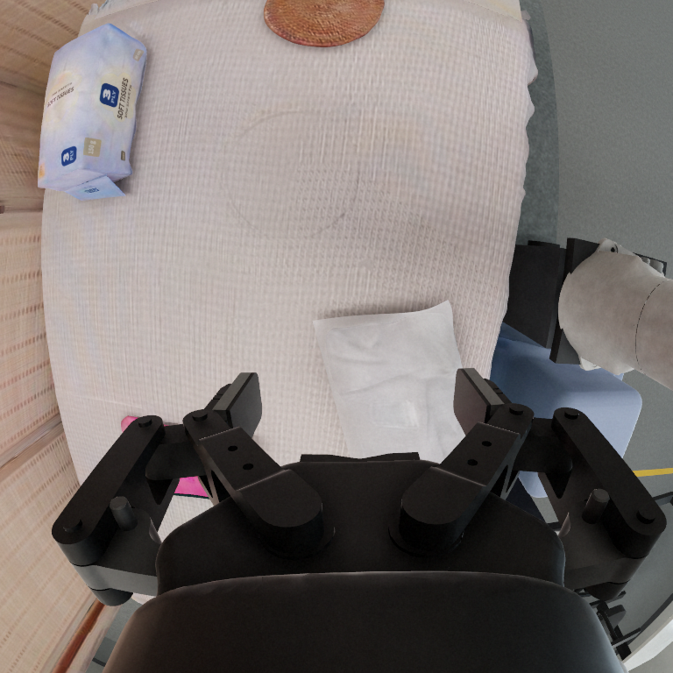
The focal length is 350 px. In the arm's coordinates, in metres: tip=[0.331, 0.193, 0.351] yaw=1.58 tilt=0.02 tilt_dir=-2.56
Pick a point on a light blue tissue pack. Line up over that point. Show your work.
Light blue tissue pack: pixel (76, 98)
Where the gripper would land: (356, 293)
Gap right in the picture ~ -0.312 m
Gap up in the picture ~ 0.274 m
Picture right, in the arm's axes = (cos(yaw), sin(yaw)) = (cos(1.58), sin(1.58)) = (-0.009, 1.000)
Picture up, in the arm's axes = (-sin(yaw), cos(yaw)) = (-1.000, -0.009)
Move = gap right * picture right + gap up * picture up = -0.312 * (-0.009, 1.000) + 0.274 * (-1.000, -0.009) = (-0.271, -0.314) m
New position = tip + move = (0.331, 0.193) + (-0.271, -0.314) = (0.060, -0.121) m
Length of the move = sqrt((-0.271)**2 + (-0.314)**2) = 0.415 m
Lined up to begin with (within 0.02 m)? 0.415 >= 0.02, so no
